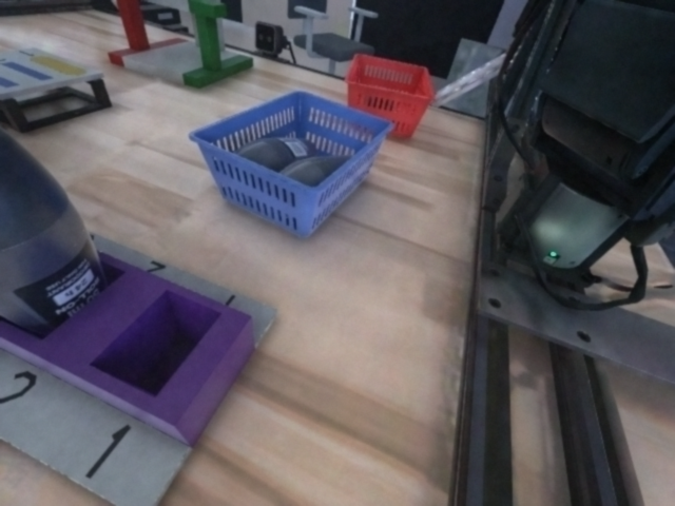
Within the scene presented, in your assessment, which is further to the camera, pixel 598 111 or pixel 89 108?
pixel 89 108

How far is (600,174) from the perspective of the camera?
18.2 cm

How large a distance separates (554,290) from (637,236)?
0.054 meters

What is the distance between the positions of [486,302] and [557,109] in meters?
0.119

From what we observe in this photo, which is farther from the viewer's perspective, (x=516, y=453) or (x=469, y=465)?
(x=516, y=453)

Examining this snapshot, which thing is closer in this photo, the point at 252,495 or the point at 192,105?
the point at 252,495

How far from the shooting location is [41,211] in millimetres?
106

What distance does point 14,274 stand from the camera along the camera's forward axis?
10.9cm

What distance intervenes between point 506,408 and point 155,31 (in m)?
0.832

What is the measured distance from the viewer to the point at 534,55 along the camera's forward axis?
336mm

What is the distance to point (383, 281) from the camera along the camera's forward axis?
0.750ft

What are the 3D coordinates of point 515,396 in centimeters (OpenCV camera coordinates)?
(10.6, 8.6, 18.0)

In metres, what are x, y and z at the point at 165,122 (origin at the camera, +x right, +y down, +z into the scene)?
(-0.201, -0.152, 0.352)

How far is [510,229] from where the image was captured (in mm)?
221

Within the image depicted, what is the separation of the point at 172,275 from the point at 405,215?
204 mm

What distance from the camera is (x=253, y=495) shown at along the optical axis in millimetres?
131

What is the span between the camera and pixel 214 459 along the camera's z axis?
13.9 centimetres
